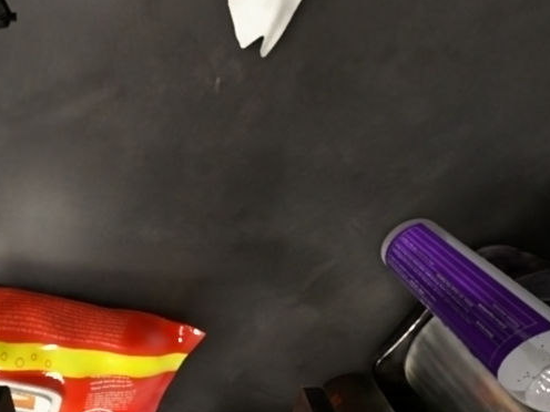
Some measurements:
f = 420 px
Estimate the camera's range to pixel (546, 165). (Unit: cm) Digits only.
38.4

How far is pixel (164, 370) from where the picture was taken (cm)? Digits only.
29.9

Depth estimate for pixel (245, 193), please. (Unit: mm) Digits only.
313

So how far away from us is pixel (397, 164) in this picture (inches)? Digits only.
13.5

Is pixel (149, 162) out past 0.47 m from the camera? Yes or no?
No.

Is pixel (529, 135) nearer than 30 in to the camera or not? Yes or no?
Yes.

